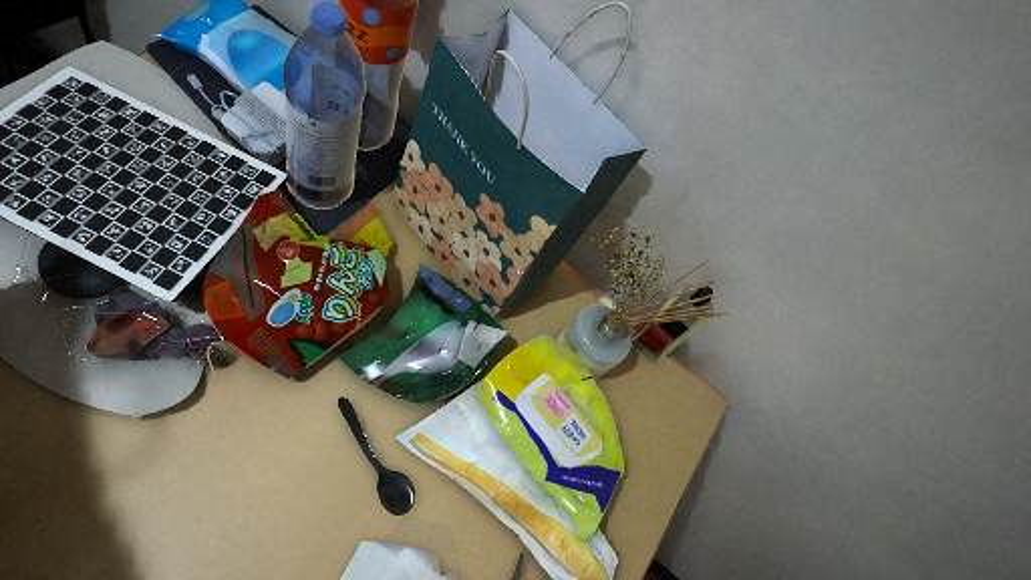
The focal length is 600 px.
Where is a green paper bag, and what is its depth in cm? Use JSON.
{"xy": [476, 160], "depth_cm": 60.9}
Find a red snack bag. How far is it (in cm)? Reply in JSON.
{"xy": [278, 305], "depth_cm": 63.1}
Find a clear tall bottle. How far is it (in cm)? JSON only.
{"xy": [313, 121], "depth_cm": 60.8}
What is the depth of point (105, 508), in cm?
54.4
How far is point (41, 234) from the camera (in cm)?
59.9
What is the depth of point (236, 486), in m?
0.585
